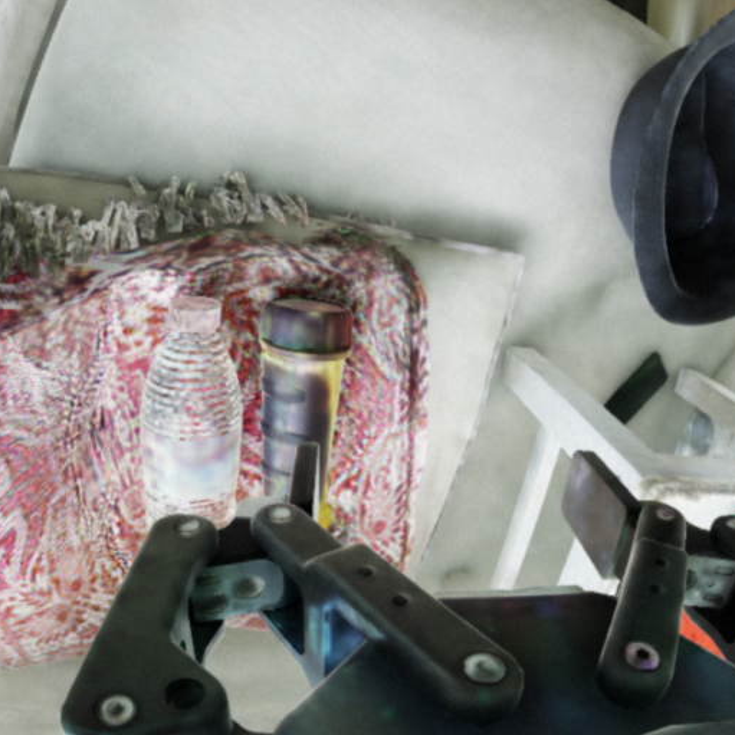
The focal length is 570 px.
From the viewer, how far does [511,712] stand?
2.57 inches

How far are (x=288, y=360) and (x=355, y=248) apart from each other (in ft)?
0.315

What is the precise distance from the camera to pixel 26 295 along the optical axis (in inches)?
10.35

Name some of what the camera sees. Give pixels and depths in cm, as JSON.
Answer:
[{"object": "black hat", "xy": [731, 138], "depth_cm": 39.6}, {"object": "red patterned folded cloth", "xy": [48, 350], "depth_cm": 26.9}]

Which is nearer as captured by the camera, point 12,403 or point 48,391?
point 12,403

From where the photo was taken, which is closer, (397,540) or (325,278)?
(325,278)

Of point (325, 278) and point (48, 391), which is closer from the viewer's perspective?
point (48, 391)

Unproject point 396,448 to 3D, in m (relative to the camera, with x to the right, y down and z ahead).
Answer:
(0.020, 0.056, 0.394)

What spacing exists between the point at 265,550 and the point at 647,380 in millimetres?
539

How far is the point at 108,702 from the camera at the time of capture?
61 millimetres

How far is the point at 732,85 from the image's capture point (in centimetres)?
37.8

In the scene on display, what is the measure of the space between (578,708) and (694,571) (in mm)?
65

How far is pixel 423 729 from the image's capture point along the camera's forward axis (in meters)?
0.065

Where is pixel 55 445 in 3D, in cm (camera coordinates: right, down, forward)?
(-19.2, 4.5, 30.9)

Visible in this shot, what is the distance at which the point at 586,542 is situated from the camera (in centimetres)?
14.5

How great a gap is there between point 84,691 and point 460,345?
0.351m

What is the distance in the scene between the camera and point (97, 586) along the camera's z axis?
366 mm

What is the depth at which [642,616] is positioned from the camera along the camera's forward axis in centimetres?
7.8
